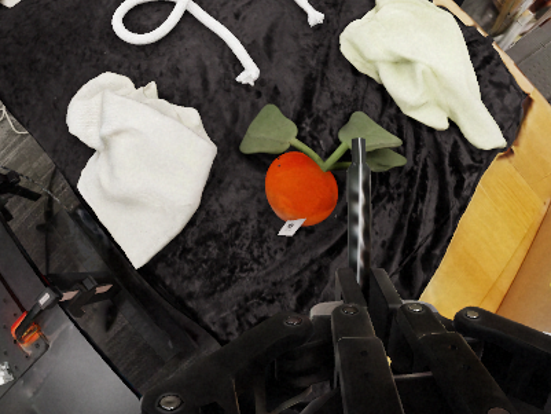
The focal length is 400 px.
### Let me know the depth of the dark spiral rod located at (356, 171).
approximately 16.3cm

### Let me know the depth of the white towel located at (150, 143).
approximately 40.9cm

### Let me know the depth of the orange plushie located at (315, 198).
approximately 41.0cm

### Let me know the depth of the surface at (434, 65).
approximately 45.4cm

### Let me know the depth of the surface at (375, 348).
approximately 9.3cm

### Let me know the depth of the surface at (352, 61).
approximately 49.0cm

